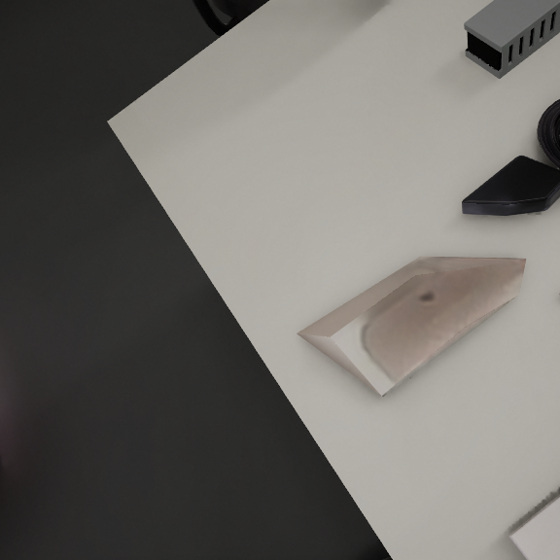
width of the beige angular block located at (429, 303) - 81 mm
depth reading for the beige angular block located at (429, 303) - 403 mm
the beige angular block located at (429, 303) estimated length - 164 mm
